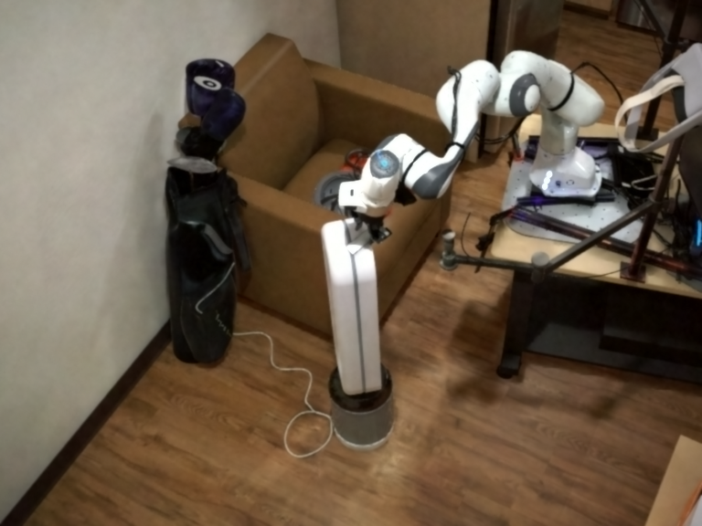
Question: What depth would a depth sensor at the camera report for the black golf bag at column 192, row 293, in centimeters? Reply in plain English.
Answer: Along the camera's viewing axis, the black golf bag at column 192, row 293 is 297 centimeters out.

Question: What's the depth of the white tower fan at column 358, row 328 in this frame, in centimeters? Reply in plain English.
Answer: The depth of the white tower fan at column 358, row 328 is 238 centimeters.

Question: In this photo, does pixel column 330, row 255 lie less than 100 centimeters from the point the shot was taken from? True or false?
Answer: False.

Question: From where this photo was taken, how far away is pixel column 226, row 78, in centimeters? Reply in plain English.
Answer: In camera coordinates, pixel column 226, row 78 has a depth of 261 centimeters.

